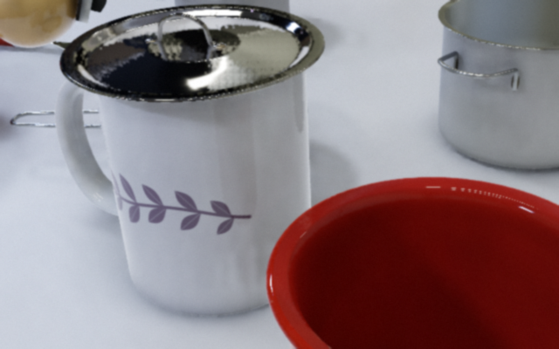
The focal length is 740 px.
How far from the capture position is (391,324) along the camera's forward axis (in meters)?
0.24

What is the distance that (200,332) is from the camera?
0.29 m

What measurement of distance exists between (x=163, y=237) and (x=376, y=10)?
394 mm

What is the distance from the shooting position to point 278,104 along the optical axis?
0.26m

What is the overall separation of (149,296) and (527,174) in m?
0.20

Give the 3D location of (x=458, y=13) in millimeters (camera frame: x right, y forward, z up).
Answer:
(100, 414, 91)

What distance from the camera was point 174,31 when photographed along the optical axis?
0.959 feet

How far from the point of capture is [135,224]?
0.936ft

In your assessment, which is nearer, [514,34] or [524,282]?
[524,282]

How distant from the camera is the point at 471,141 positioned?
386mm

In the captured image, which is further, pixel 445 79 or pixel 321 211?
pixel 445 79

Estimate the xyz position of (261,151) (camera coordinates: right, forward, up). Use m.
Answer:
(-0.006, 0.265, 0.008)

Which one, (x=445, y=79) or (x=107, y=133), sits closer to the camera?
(x=107, y=133)

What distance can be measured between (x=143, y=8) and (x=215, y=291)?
1.392ft

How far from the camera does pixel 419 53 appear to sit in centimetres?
52.7

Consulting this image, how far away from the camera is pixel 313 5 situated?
635 mm

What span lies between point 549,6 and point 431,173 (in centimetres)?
12.6
